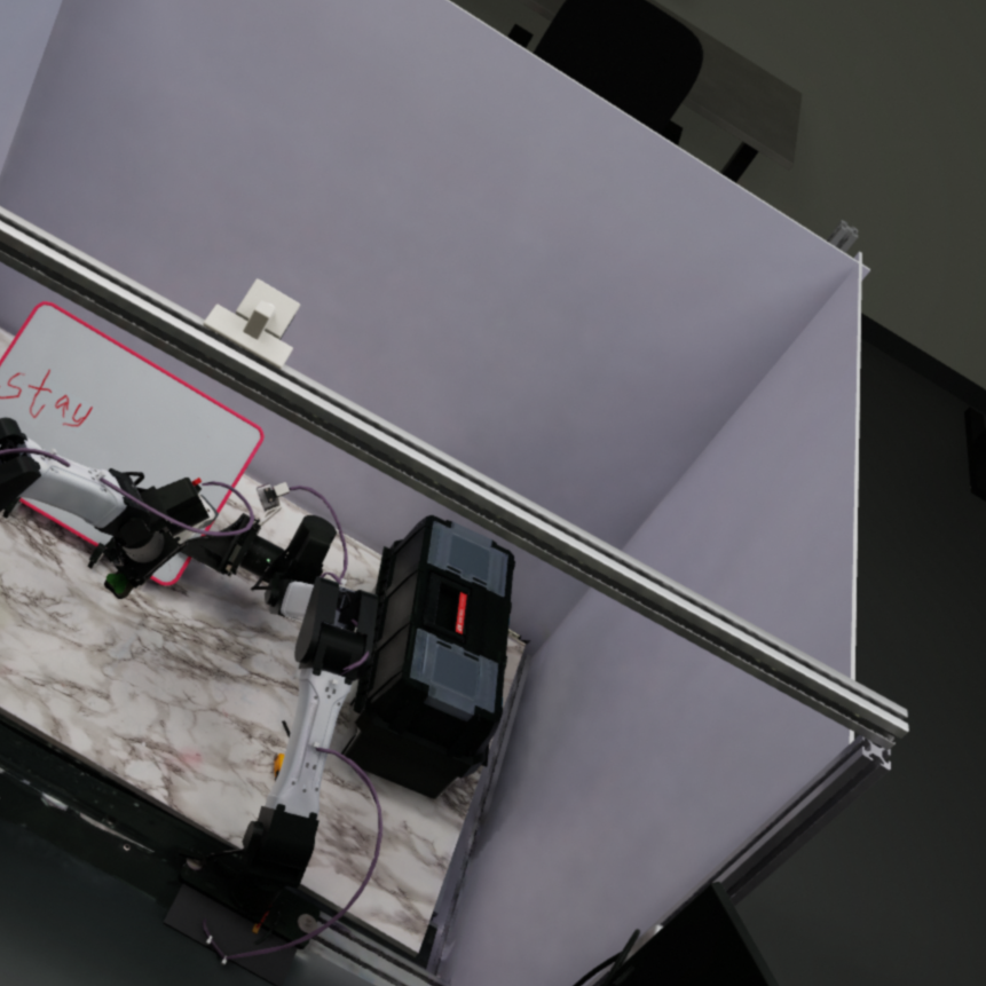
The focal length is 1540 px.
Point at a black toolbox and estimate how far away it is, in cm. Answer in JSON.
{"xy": [426, 654], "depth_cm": 231.9}
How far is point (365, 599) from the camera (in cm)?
215.9
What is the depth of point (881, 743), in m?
1.375
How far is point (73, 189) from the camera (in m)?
2.525
